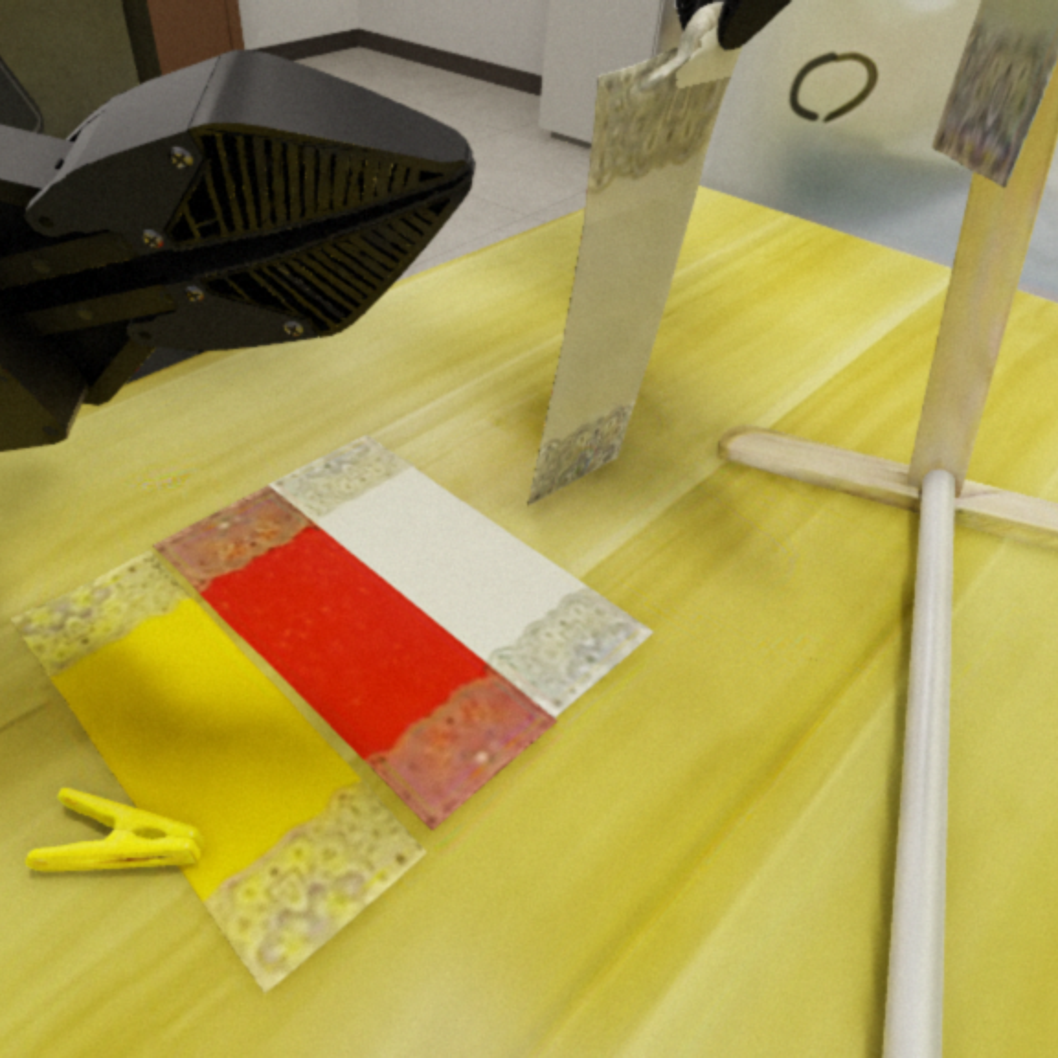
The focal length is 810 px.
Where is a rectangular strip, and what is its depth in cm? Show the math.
Pixel: (645, 241)
Opposite edges: (540, 499), (674, 48)
Apparent span = sqrt((674 - 540)^2 + (499 - 48)^2) = 470 px
Physical span: about 20.9 cm
Distance = focal length * physical span / apparent span = 810 * 20.9 / 470 = 36.0 cm
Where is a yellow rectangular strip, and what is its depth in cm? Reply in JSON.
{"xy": [305, 803], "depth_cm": 30.6}
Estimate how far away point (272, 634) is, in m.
0.365
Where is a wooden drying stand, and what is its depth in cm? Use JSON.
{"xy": [967, 318], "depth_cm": 37.7}
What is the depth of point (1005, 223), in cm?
34.7
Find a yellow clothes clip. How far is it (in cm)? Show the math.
Pixel: (146, 834)
Opposite edges: (113, 800), (113, 868)
Apparent span = 868 - 800 = 68 px
Physical span: about 2.3 cm
Distance = focal length * physical span / apparent span = 810 * 2.3 / 68 = 27.4 cm
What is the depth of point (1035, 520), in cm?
42.5
